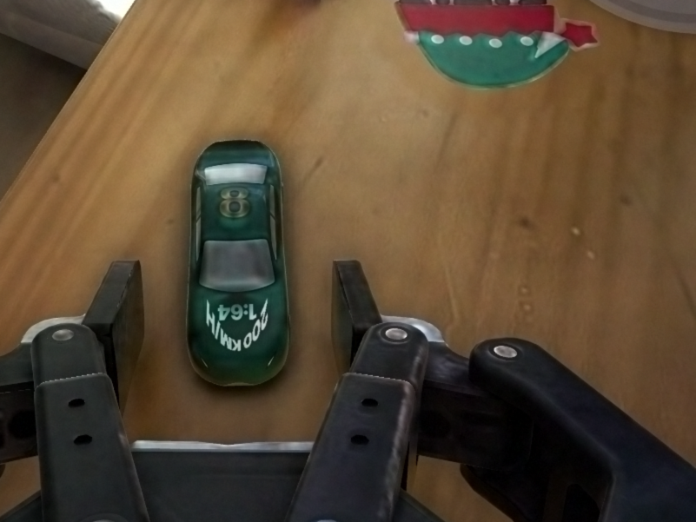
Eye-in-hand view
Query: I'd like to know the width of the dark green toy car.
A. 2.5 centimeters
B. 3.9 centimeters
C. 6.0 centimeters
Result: A. 2.5 centimeters
